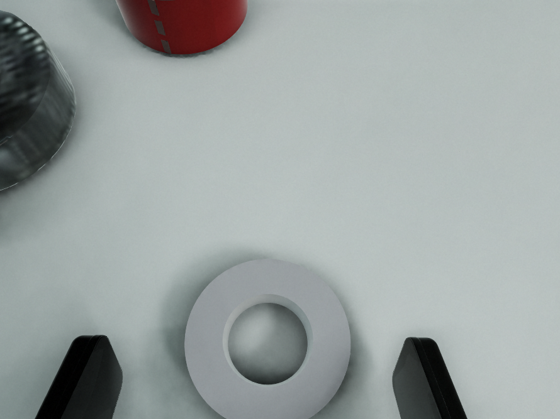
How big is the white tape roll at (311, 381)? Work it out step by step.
Actual size ≈ 4.6 cm
Edges: (208, 403), (327, 284)
Size in the image = √((327 - 208)² + (403 - 284)²) = 168 px
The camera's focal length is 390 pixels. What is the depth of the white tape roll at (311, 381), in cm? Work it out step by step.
Depth = focal length × actual size / size in the image = 390 × 4.6 / 168 = 10.7 cm
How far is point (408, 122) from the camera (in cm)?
15.2
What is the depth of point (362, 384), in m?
0.12
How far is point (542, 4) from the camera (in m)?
0.17
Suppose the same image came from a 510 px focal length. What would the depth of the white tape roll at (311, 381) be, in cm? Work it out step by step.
Depth = focal length × actual size / size in the image = 510 × 4.6 / 168 = 14.0 cm
